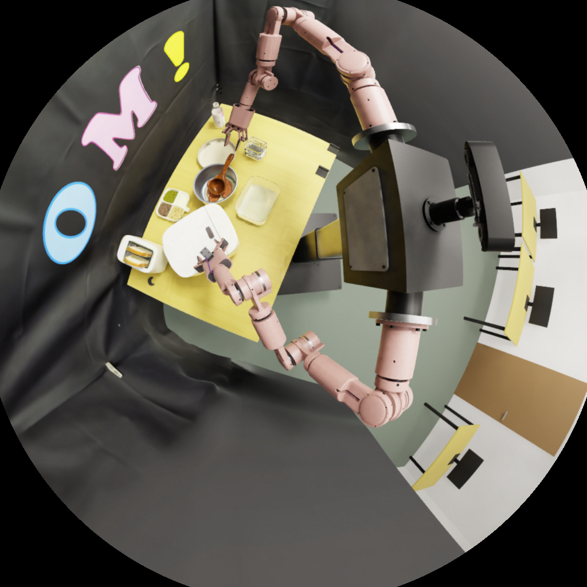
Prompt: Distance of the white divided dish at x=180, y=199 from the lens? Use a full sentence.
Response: The distance from the camera to the white divided dish at x=180, y=199 comes out to 914 mm.

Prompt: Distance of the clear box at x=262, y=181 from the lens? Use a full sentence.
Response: The distance from the camera to the clear box at x=262, y=181 comes out to 905 mm.

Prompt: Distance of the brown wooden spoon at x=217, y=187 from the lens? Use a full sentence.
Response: The distance from the camera to the brown wooden spoon at x=217, y=187 comes out to 911 mm.

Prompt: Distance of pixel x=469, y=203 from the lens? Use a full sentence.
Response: The distance from the camera to pixel x=469, y=203 comes out to 233 mm.

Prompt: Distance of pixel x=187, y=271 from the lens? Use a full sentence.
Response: The distance from the camera to pixel x=187, y=271 comes out to 792 mm.

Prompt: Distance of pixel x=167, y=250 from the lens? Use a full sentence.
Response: The distance from the camera to pixel x=167, y=250 comes out to 766 mm.

